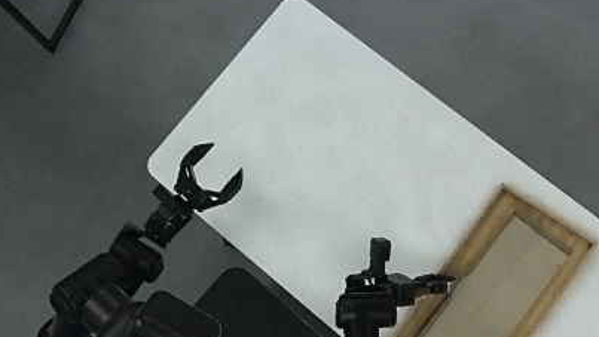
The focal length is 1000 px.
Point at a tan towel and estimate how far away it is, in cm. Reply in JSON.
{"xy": [477, 293], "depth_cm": 232.3}
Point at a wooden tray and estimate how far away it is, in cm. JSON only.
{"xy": [538, 306], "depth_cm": 231.8}
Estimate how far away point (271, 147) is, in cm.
251.5
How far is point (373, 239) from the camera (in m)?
2.218
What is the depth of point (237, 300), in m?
2.936
